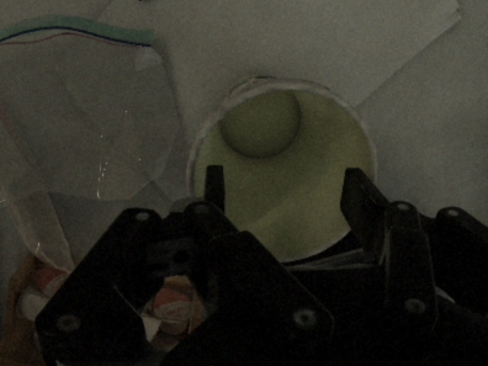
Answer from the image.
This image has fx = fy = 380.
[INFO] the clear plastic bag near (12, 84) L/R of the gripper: left
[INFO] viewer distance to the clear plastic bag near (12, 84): 0.253m
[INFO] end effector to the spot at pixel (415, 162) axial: 0.120m
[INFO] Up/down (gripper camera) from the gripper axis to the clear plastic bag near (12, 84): up
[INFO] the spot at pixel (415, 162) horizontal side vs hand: right
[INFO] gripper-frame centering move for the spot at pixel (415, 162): right: 0.142m / down: 0.040m
